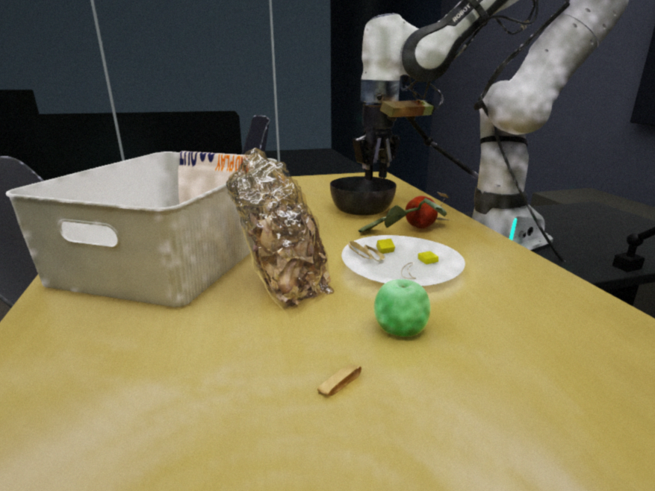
Please tell me the depth of the white plastic bin located at (116, 213) as seen from the camera. Give it in millimetres. Number only. 607
In this picture, how far from the camera is the red ball-shaped produce located at (419, 210)? Give it in millimetres. Number only. 938
From where this photo was taken, how far away is the green apple located at (410, 316)? Give it in millimetres. Number only. 552
delta depth the spot at pixel (623, 164) vs the spot at pixel (595, 375)? Give it in millimetres. Number only. 1806
Depth of the black bowl located at (382, 195) from the viewer? Give it in millimetres. Number only. 1036
distance the white plastic bin located at (116, 213) and the black bowl located at (382, 195)
Give it in millimetres. Number only. 607
What distance separates the spot at pixel (87, 357) from the camera? Give it in millimetres. Number only. 545
Does the spot at pixel (276, 465) lie farther from the camera than the spot at pixel (229, 252)? no
